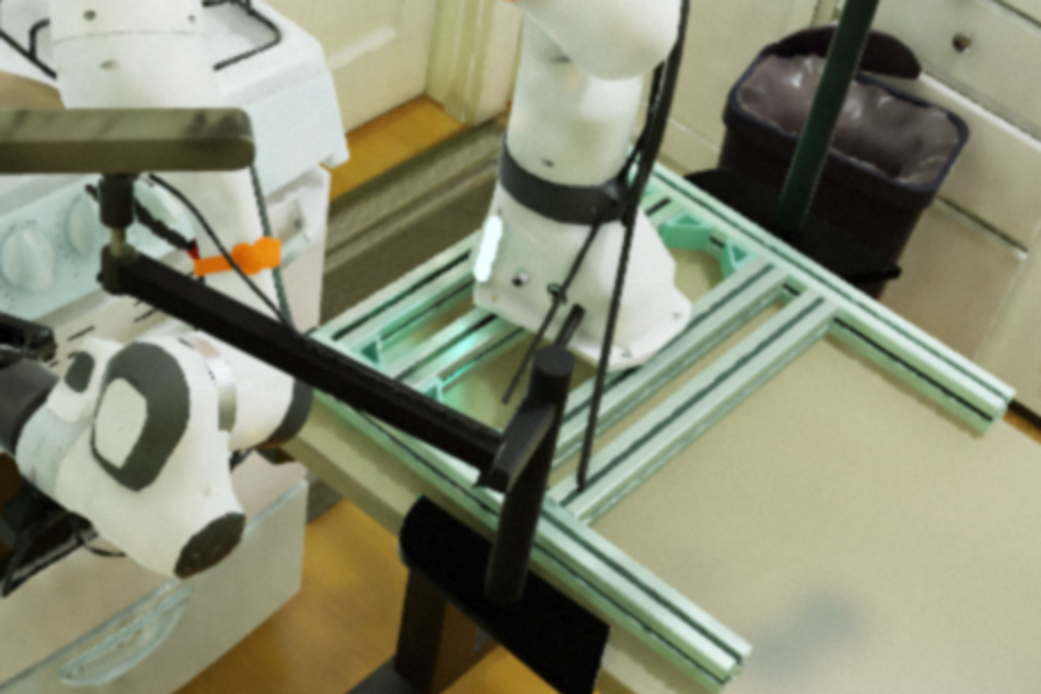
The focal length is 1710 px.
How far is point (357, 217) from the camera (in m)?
2.965
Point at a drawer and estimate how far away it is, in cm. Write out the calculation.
Location: (1003, 55)
Edge pixels: (968, 85), (1010, 11)
Apparent size = √((1010 - 968)² + (85 - 11)²) = 85 px
Physical size ≈ 13.1 cm
Distance from the camera = focal length · physical size / apparent size = 1710 · 13.1 / 85 = 263.5 cm
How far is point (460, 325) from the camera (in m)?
1.614
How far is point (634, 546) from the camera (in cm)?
152.5
